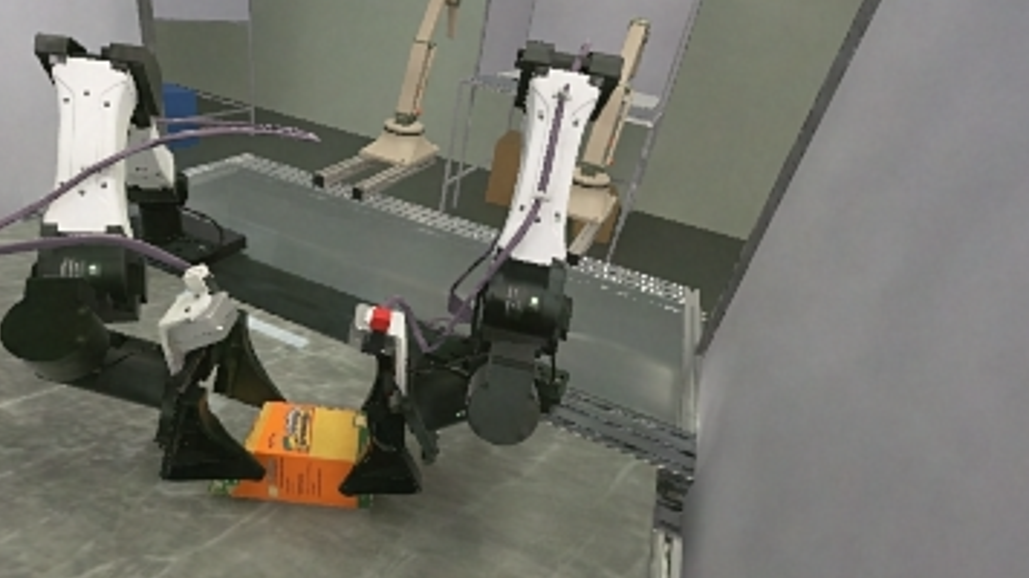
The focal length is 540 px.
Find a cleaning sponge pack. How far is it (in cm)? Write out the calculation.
Position in the image: (290, 434)
Edge pixels: (289, 502), (299, 404)
Size in the image = sqrt((299 - 289)**2 + (502 - 404)**2) = 99 px
Actual size ~ 9.4 cm
Depth = focal length * actual size / size in the image = 540 * 9.4 / 99 = 51.3 cm
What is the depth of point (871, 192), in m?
0.446
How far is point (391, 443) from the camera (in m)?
0.468
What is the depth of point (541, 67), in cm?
49.1
